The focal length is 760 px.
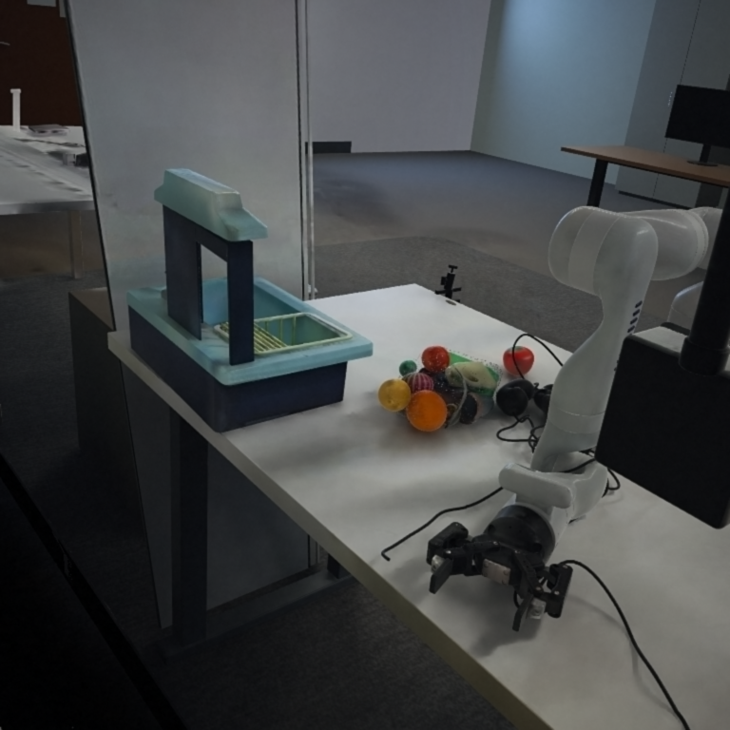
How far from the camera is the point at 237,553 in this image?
1.81 m

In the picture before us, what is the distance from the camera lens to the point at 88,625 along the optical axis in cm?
172.2

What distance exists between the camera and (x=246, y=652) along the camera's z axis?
1692 millimetres

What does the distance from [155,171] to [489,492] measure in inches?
35.10

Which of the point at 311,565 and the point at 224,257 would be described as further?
the point at 311,565

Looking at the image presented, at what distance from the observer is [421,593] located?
2.699 ft

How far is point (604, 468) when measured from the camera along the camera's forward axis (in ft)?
3.22

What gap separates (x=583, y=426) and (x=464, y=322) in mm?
723

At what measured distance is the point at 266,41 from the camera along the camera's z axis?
1521 mm

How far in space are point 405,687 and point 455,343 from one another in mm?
757

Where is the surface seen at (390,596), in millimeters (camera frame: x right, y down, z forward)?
(28, 254, 834)

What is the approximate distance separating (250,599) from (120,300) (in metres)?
0.81

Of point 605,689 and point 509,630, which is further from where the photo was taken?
point 509,630

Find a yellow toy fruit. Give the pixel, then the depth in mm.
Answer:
(394, 395), 1132 mm

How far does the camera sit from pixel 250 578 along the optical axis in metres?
1.86

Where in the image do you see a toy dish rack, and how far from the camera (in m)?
[294, 347], 1.125 m

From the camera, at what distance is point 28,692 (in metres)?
1.54

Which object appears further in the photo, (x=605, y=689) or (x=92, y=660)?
(x=92, y=660)

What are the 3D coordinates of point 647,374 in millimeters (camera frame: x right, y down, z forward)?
(190, 7, 510)
